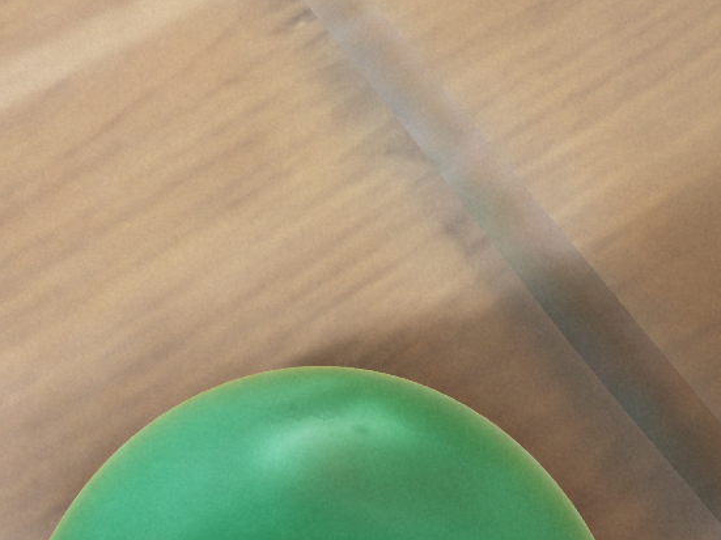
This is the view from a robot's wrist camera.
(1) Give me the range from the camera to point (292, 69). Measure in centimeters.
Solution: 16.2 centimeters
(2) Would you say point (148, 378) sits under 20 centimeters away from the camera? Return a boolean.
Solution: true
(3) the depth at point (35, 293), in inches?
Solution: 5.6 inches
